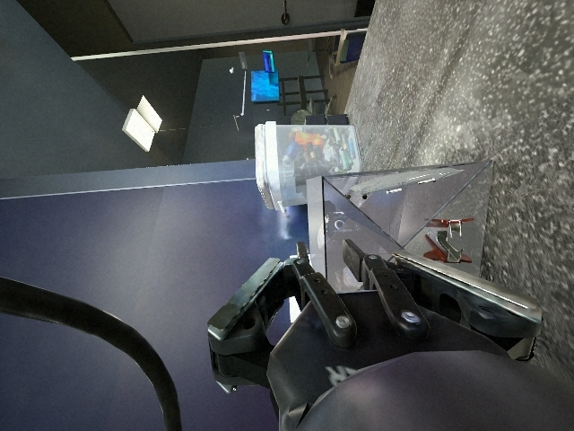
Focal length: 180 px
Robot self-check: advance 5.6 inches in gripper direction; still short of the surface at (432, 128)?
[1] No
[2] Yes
1
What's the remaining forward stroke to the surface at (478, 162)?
1.2 centimeters
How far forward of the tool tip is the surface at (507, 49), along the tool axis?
1.0 centimeters
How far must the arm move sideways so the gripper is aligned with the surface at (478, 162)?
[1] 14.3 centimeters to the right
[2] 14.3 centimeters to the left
1
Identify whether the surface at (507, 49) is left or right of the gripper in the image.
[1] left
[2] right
2
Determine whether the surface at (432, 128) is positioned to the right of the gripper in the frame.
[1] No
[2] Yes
2
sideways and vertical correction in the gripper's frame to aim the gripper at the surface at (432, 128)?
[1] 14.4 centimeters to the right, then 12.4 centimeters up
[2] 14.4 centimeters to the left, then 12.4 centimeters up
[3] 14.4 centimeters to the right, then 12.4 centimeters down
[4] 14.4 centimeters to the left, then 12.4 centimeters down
1
